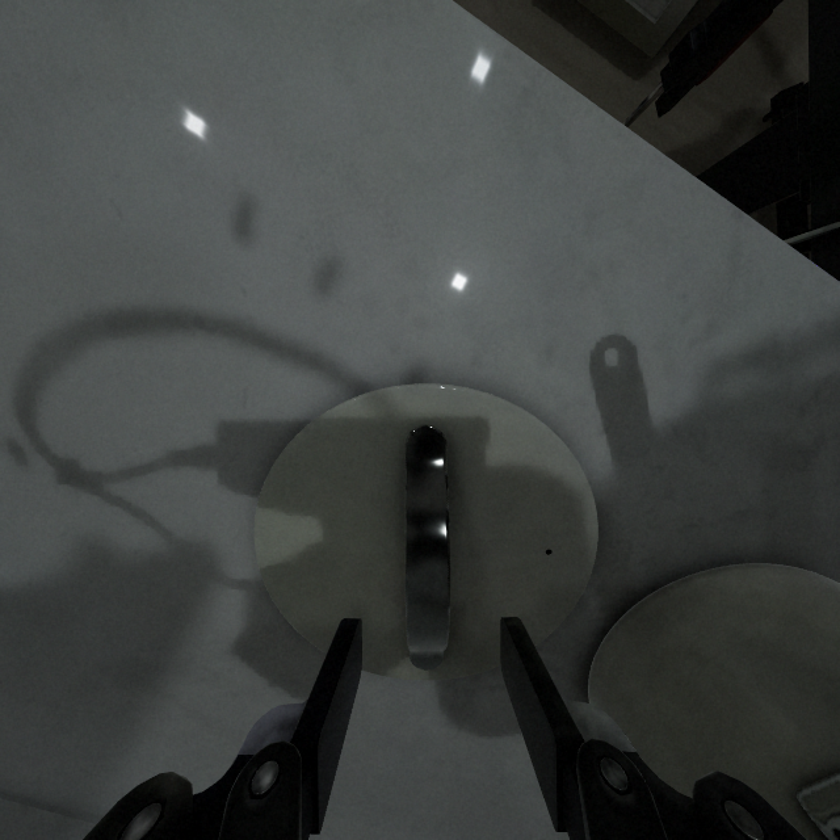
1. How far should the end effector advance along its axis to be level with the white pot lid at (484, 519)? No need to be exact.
Around 2 in to go.
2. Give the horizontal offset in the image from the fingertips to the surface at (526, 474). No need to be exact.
Looks like 2 in right.
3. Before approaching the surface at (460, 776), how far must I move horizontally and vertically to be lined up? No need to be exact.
The move is 1 in right and 9 in down.
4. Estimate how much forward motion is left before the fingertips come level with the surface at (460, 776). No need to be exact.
5 in from the fingertips.
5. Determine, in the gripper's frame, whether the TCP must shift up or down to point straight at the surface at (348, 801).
For pointing at the surface at (348, 801), the required vertical shift in gripper coordinates is down.
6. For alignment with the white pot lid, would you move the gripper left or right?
Going by the photo, right.
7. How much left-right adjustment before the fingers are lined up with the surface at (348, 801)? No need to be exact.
About 3 in left, I think.
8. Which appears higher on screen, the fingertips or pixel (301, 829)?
In the picture, the fingertips appear higher than pixel (301, 829).
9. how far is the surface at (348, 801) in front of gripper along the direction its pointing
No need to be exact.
The surface at (348, 801): 5 in.
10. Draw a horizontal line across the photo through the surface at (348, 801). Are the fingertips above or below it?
In the photo, the fingertips are above the surface at (348, 801).
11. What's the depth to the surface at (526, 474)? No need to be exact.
It's roughly 5 in from the lens.
